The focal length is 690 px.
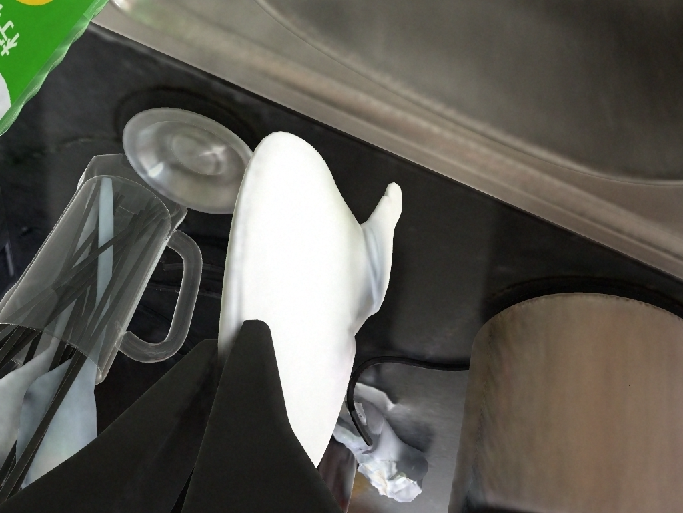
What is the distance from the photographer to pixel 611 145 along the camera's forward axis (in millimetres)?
374

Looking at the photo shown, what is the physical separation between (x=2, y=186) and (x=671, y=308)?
0.47 metres

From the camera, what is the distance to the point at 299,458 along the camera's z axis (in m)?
0.06

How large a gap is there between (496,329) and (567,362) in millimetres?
61

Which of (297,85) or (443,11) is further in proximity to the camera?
(443,11)

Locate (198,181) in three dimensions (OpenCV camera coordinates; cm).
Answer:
(-9.0, -4.7, 43.6)

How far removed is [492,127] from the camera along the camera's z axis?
1.195 ft

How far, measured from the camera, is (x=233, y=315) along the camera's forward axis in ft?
0.32

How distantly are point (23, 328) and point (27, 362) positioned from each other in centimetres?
2.0

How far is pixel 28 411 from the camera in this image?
1.230 ft

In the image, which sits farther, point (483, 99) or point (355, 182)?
point (355, 182)

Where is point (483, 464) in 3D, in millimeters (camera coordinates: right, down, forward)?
(81, 118, 394)

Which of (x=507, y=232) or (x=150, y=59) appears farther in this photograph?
(x=507, y=232)

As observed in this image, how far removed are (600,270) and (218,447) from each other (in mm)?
394

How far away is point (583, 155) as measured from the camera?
36.9 cm

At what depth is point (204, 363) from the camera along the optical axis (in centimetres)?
9.1

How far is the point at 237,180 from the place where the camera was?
0.42 meters
